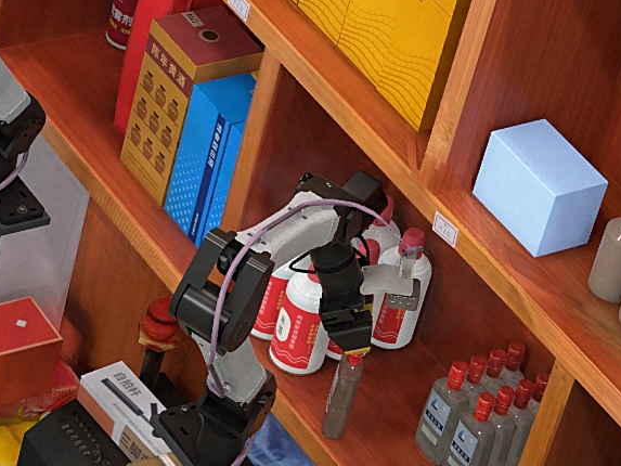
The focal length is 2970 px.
(1) How wide is the light blue box at 561,207, so I know how far to open the claw? Use metres.
Solution: 0.18 m
(2) So how far away from us is the light blue box at 561,207 in this picture? Use metres.
Solution: Roughly 3.66 m.
